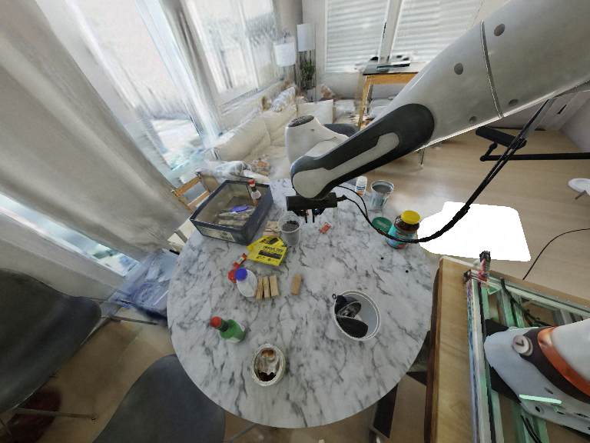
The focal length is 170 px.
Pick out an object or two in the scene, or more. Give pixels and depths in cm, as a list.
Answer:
- cup (290, 233): 67.6 cm
- white bottle (246, 288): 56.8 cm
- chair (51, 334): 91.8 cm

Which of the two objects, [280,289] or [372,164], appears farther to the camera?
[280,289]

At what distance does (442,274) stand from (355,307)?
0.389 meters

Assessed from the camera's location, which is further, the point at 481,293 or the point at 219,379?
the point at 481,293

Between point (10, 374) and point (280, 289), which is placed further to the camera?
point (10, 374)

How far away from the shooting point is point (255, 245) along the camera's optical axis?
78.6 centimetres

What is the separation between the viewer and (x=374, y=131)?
0.239m

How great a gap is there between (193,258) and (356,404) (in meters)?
0.759

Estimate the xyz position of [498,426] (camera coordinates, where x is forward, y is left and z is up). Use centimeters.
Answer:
(38.3, -44.9, -45.1)

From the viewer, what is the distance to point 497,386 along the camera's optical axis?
0.414 meters

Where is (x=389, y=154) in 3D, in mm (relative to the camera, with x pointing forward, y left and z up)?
(247, -135, 94)

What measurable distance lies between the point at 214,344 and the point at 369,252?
0.636 m

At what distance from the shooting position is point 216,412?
0.657m

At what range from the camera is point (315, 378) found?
1.554 ft

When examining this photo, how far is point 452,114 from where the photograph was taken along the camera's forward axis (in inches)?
8.18

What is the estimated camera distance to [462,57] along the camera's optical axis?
188 millimetres

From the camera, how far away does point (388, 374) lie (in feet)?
1.518

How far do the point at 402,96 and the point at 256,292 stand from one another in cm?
65.4
